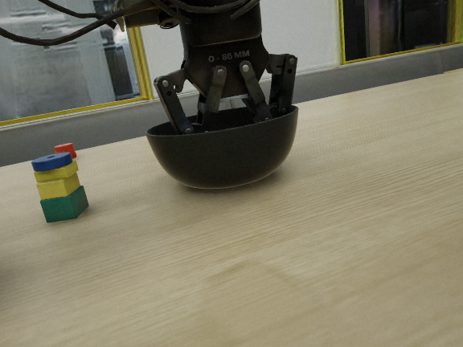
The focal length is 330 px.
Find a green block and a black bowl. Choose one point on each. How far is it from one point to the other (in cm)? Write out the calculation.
Green block: at (70, 209), depth ≈ 32.8 cm
Black bowl: at (212, 154), depth ≈ 30.0 cm
Offset across the image ≈ 15.1 cm
Depth offset = 32.8 − 30.0 = 2.8 cm
Straight-line distance = √(offset across the image² + depth offset²) = √(15.1² + 2.8²) = 15.4 cm
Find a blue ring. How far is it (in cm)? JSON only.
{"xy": [51, 164], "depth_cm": 31.6}
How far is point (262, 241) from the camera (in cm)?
22.8
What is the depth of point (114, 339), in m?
0.161
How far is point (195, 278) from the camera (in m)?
0.199
